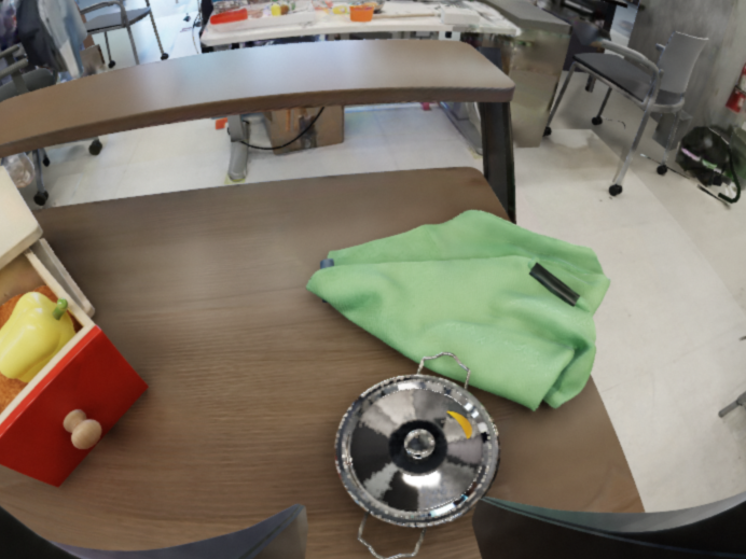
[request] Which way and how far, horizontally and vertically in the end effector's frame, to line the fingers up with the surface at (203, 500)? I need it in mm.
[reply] Left: 108 mm, down: 120 mm
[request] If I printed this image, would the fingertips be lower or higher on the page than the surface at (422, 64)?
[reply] Lower
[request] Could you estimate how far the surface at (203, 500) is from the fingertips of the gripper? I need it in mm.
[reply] 187 mm
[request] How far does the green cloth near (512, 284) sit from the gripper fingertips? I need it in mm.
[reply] 268 mm
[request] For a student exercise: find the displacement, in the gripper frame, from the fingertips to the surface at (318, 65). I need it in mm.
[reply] Left: 44 mm, up: 174 mm, forward: 329 mm
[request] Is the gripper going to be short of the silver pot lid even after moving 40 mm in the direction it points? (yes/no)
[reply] Yes
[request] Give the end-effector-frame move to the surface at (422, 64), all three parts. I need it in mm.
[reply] Right: 59 mm, up: 177 mm, forward: 337 mm
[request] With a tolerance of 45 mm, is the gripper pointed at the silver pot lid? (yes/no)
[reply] No
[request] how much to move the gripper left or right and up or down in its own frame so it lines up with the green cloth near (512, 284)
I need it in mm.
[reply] Right: 126 mm, down: 20 mm
